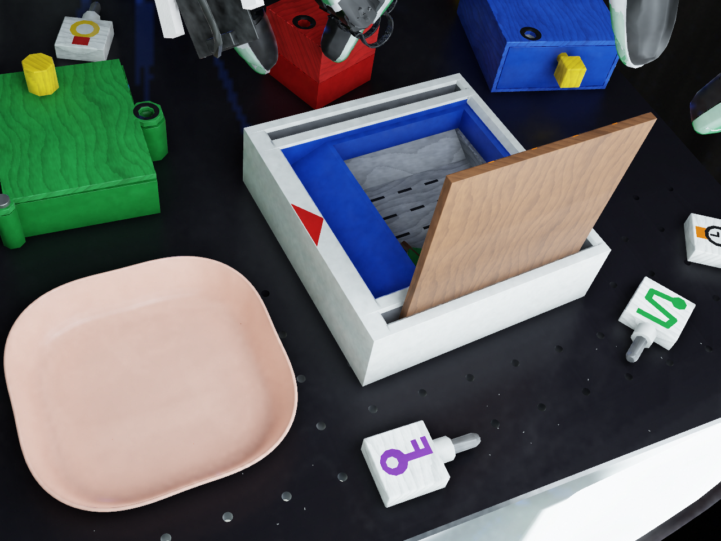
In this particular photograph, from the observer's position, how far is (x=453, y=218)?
14.25 inches

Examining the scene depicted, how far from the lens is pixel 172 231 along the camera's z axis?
0.493m

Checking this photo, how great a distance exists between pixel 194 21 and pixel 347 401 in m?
0.208

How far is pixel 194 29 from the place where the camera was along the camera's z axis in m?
0.365

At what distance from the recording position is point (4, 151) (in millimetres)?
470

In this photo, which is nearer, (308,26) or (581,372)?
(581,372)

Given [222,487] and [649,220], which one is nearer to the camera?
[222,487]

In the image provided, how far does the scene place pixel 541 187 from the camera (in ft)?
1.243

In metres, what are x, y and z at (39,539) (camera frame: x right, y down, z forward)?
(-0.148, 0.124, 0.373)

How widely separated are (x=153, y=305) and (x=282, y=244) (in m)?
0.086

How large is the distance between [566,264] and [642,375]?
82mm

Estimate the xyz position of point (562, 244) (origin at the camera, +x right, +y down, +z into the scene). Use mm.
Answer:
(111, -14, 445)

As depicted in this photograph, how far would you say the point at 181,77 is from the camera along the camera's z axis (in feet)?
1.900

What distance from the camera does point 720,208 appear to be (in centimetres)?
56.7

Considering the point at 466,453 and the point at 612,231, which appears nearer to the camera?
the point at 466,453

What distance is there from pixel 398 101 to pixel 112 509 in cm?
30.5

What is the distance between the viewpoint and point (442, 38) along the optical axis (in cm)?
64.7

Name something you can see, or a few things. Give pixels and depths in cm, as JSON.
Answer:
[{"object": "green box", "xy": [53, 164], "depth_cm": 46.8}, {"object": "large box", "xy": [366, 313], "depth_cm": 41.7}, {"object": "wooden lid", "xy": [553, 220], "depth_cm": 41.4}, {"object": "pink dish", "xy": [181, 338], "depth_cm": 44.5}, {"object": "white block", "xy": [663, 318], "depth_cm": 48.4}]
